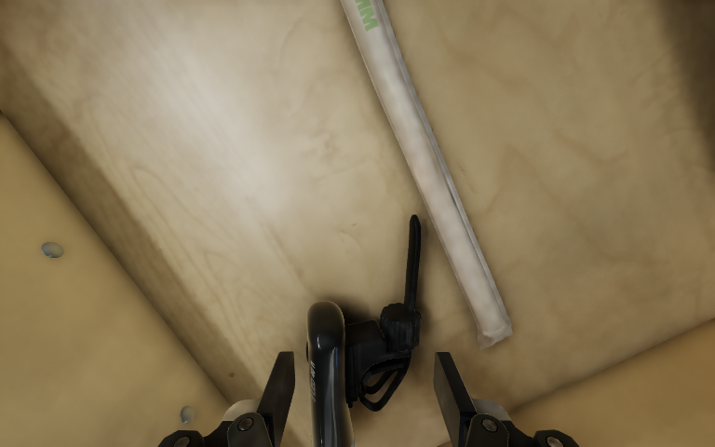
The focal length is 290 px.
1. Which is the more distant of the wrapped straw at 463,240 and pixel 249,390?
Pixel 249,390.
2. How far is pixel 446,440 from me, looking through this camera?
About 17.9 centimeters.
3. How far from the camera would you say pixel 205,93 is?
About 14.0 centimeters.
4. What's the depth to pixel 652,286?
About 15.9 centimeters.
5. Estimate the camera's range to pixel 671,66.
About 13.7 centimeters.
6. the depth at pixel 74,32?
About 13.4 centimeters.
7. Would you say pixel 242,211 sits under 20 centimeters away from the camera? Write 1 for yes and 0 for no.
1
